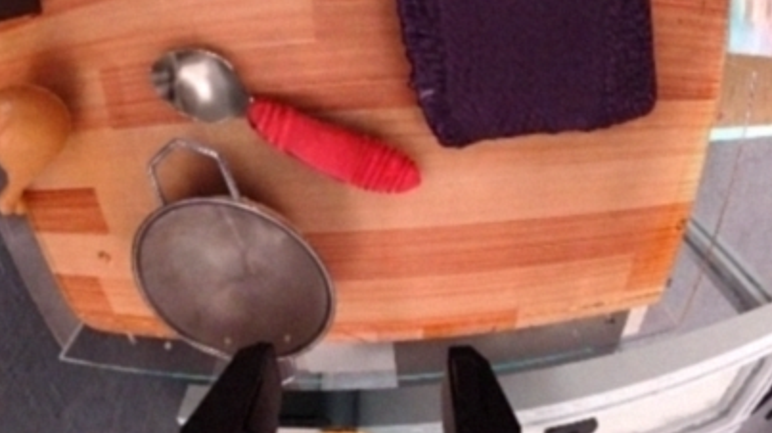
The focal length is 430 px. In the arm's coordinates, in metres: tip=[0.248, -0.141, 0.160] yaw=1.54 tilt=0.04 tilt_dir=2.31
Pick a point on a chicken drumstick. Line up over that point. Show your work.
Chicken drumstick: at (8, 117)
Spot straight below the gripper: (364, 217)
Gap right in the picture ≈ -0.153 m
Gap up in the picture ≈ 0.069 m
Picture right, in the arm's axes = (cos(yaw), sin(yaw)) = (cos(1.54), sin(1.54)) = (0.031, 1.000)
Picture up, in the arm's axes = (-sin(yaw), cos(yaw)) = (-1.000, 0.031)
Move = gap right × picture right + gap up × picture up = -0.153 × (0.031, 1.000) + 0.069 × (-1.000, 0.031) = (-0.074, -0.151) m
Goal = tip + move = (0.248, -0.141) + (-0.074, -0.151) = (0.174, -0.292) m
Length of the move = √((-0.074)² + (-0.151)²) = 0.168 m
Lined up before moving (within 0.02 m)? 0.168 ≥ 0.02, so no
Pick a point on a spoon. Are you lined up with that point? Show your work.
Spoon: at (338, 154)
Spot straight below the gripper: (364, 217)
Gap right in the picture ≈ -0.009 m
Gap up in the picture ≈ 0.040 m
Picture right, in the arm's axes = (cos(yaw), sin(yaw)) = (cos(1.54), sin(1.54)) = (0.031, 1.000)
Picture up, in the arm's axes = (-sin(yaw), cos(yaw)) = (-1.000, 0.031)
Move = gap right × picture right + gap up × picture up = -0.009 × (0.031, 1.000) + 0.040 × (-1.000, 0.031) = (-0.040, -0.008) m
Goal = tip + move = (0.248, -0.141) + (-0.040, -0.008) = (0.208, -0.149) m
Length of the move = √((-0.040)² + (-0.008)²) = 0.041 m
Lined up (within 0.02 m)? 0.041 ≥ 0.02, so no
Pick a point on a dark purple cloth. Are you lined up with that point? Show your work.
Dark purple cloth: at (522, 50)
Spot straight below the gripper: (364, 217)
Gap right in the picture ≈ 0.064 m
Gap up in the picture ≈ 0.082 m
Picture right, in the arm's axes = (cos(yaw), sin(yaw)) = (cos(1.54), sin(1.54)) = (0.031, 1.000)
Picture up, in the arm's axes = (-sin(yaw), cos(yaw)) = (-1.000, 0.031)
Move = gap right × picture right + gap up × picture up = 0.064 × (0.031, 1.000) + 0.082 × (-1.000, 0.031) = (-0.080, 0.067) m
Goal = tip + move = (0.248, -0.141) + (-0.080, 0.067) = (0.168, -0.074) m
Length of the move = √((-0.080)² + 0.067²) = 0.104 m
Lined up (within 0.02 m)? 0.104 ≥ 0.02, so no
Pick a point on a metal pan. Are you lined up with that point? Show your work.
Metal pan: at (242, 290)
Spot straight below the gripper: (364, 217)
Gap right in the picture ≈ -0.068 m
Gap up in the picture ≈ -0.045 m
Picture right, in the arm's axes = (cos(yaw), sin(yaw)) = (cos(1.54), sin(1.54)) = (0.031, 1.000)
Picture up, in the arm's axes = (-sin(yaw), cos(yaw)) = (-1.000, 0.031)
Move = gap right × picture right + gap up × picture up = -0.068 × (0.031, 1.000) + (-0.045) × (-1.000, 0.031) = (0.043, -0.069) m
Goal = tip + move = (0.248, -0.141) + (0.043, -0.069) = (0.291, -0.210) m
Length of the move = √(0.043² + (-0.069)²) = 0.081 m
Lined up (within 0.02 m)? 0.081 ≥ 0.02, so no
